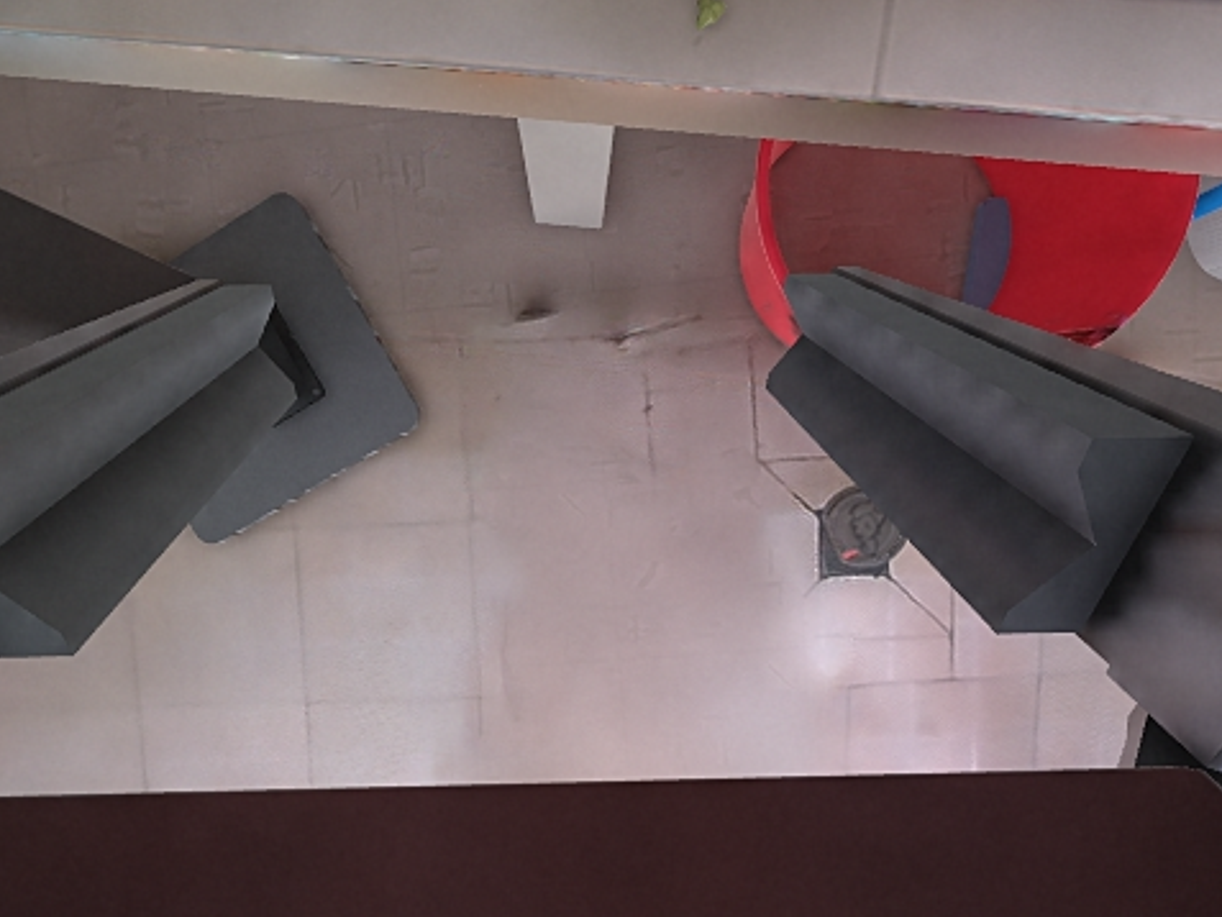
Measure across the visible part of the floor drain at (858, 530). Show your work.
Real size ≈ 11.2 cm
Edges: (832, 504), (883, 555)
Size in pixels = √((883 - 832)² + (555 - 504)²) = 72 px
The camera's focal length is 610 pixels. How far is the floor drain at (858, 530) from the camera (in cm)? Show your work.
Distance = focal length · real size / size in pixels = 610 · 11.2 / 72 = 94.9 cm
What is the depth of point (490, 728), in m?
1.013
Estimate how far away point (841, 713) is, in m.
0.973
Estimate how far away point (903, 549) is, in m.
0.949
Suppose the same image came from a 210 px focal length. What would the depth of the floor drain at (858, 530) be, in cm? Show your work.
Distance = focal length · real size / size in pixels = 210 · 11.2 / 72 = 32.7 cm
